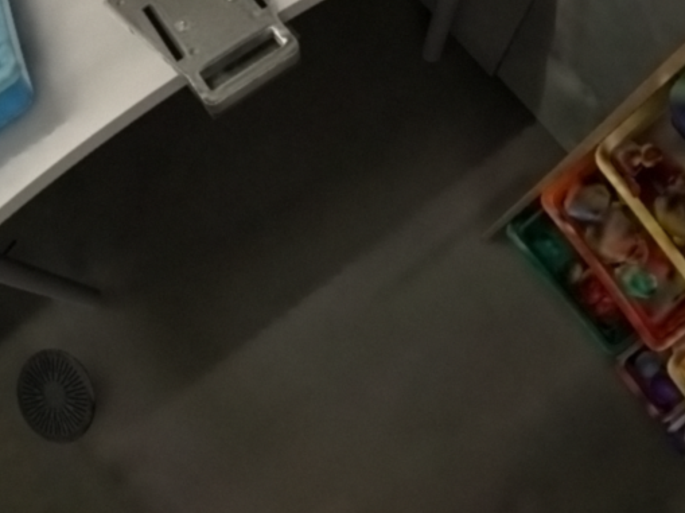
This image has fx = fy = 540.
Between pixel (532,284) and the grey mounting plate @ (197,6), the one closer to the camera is the grey mounting plate @ (197,6).
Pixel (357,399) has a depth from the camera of 114.4 cm.
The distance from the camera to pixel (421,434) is 113.0 cm.
